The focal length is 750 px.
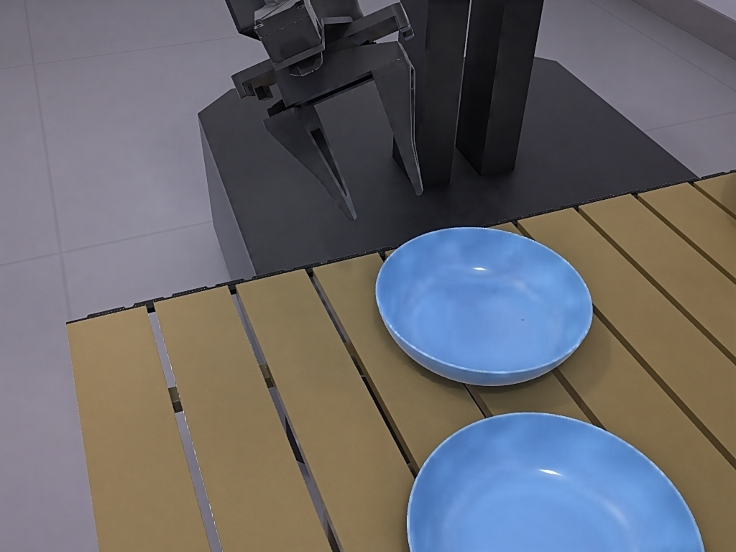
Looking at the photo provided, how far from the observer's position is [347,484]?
1.291 ft

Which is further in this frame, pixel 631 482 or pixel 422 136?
pixel 422 136

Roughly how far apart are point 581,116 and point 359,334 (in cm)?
76.7

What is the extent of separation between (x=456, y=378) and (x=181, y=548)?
17.2cm

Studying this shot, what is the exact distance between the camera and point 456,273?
0.516 m

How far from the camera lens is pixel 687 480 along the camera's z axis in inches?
15.74

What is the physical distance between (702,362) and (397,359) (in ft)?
0.624

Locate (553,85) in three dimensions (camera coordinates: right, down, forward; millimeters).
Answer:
(295, -303, 1189)

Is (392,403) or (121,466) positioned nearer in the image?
(121,466)

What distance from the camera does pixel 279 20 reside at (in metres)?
0.332

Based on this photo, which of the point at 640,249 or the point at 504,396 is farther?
the point at 640,249

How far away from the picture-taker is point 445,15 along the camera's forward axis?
2.692 feet

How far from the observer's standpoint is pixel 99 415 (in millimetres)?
424

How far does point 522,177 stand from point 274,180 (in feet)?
1.071

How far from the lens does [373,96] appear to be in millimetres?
1148

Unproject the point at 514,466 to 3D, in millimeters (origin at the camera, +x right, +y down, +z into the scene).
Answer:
(78, 101, 396)

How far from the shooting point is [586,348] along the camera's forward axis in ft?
1.548

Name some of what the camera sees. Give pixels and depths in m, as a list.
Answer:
- blue dish [448,284]: 0.511 m
